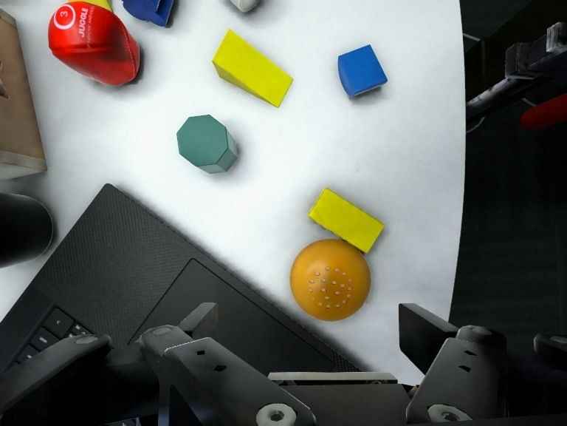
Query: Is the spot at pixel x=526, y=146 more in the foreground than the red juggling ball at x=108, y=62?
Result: no
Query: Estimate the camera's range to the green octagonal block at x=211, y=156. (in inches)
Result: 7.9 inches
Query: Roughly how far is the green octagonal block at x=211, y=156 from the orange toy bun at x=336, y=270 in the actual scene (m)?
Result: 0.134 meters
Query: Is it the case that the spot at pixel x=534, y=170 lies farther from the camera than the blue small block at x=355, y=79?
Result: yes
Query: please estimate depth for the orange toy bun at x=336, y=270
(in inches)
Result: 8.7 inches
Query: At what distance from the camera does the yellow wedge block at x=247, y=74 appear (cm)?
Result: 22.5 centimeters
